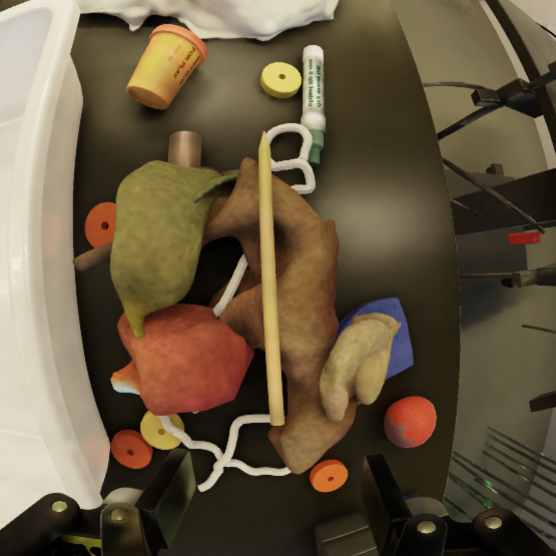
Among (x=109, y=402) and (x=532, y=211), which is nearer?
(x=109, y=402)

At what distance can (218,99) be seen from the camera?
212mm

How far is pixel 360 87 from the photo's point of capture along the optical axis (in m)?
0.237

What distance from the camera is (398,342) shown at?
0.765 ft

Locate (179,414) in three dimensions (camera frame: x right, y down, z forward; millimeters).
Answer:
(-79, 110, 211)

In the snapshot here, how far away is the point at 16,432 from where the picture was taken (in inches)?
6.81

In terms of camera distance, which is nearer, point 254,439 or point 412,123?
point 254,439

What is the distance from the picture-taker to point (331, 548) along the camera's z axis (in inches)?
7.70

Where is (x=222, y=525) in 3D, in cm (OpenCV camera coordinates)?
(-5.8, 24.7, 21.8)

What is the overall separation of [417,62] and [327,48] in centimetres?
138.2

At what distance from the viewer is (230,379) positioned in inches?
5.97

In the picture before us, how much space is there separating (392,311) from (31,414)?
0.333 metres

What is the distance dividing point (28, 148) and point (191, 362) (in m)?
0.131

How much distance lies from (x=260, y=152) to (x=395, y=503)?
0.183m

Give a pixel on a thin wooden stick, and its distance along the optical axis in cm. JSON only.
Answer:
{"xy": [263, 201], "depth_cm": 16.3}

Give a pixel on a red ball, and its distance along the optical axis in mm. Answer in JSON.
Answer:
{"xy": [412, 427], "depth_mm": 207}

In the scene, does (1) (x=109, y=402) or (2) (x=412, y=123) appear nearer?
(1) (x=109, y=402)

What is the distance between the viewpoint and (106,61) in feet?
0.616

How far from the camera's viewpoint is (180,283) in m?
0.153
